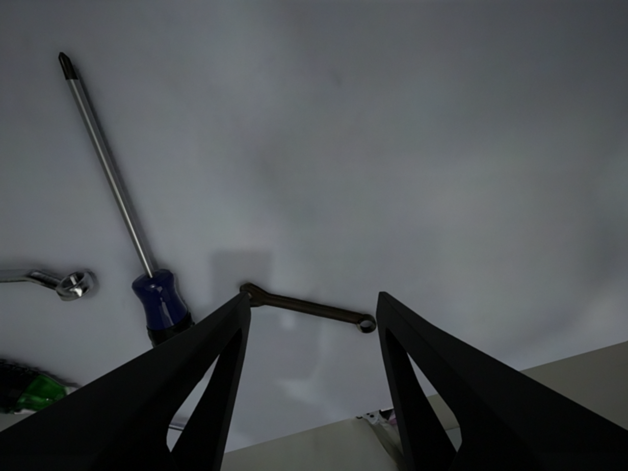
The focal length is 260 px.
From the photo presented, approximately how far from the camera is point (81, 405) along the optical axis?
46 millimetres

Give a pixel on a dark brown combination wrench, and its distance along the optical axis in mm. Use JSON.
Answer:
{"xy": [254, 299], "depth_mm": 228}

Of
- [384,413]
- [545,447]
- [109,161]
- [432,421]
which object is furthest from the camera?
[384,413]

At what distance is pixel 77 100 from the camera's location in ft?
0.50

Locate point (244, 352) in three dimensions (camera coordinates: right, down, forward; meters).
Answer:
(-0.028, 0.046, 0.104)

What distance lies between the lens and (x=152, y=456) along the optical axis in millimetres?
49

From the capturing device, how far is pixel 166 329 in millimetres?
207

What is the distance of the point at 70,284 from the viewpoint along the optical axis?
0.21 metres

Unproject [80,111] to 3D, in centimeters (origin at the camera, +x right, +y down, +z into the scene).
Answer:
(-13.8, -7.3, 15.6)

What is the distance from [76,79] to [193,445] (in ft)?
0.64

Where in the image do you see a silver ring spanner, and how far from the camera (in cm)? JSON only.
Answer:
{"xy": [80, 283], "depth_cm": 20.7}

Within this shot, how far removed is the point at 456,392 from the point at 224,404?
70 millimetres

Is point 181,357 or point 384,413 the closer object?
point 181,357

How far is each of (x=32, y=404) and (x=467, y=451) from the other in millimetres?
384

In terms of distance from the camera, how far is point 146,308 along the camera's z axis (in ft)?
0.67

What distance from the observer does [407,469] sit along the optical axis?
0.271ft

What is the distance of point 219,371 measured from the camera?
0.09 meters

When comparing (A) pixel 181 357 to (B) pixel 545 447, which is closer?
(B) pixel 545 447
